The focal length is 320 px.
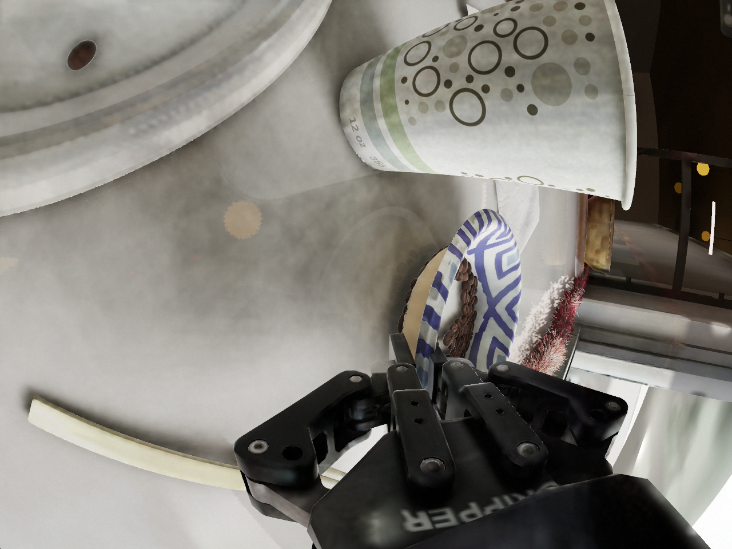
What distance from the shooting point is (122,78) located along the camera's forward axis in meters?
0.063

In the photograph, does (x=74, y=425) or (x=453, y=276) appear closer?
(x=74, y=425)

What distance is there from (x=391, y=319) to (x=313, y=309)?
5.9 cm

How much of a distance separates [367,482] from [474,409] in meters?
0.040

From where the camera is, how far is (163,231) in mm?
86

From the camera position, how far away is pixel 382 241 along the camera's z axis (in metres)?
0.166

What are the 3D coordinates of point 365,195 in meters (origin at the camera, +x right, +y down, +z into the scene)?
(0.000, -0.038, 0.151)

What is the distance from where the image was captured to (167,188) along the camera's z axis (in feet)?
0.278

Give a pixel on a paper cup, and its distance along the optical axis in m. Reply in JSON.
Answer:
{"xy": [575, 112], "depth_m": 0.065}

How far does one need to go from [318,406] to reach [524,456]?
63 millimetres

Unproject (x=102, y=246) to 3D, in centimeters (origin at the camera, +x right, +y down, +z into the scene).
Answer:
(-7.8, -0.8, 7.2)

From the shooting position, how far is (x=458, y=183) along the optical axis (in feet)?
0.724

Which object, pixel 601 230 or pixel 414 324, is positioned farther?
pixel 601 230

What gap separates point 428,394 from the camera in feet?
0.312

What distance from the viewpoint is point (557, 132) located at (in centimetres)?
7.3

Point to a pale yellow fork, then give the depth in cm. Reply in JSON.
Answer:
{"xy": [155, 456], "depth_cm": 8.0}

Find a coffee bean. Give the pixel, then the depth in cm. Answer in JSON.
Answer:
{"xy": [470, 286], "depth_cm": 23.4}

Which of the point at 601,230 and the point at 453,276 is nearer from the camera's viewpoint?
the point at 453,276

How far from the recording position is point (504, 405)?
8.5cm

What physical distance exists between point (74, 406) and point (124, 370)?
2.4 centimetres
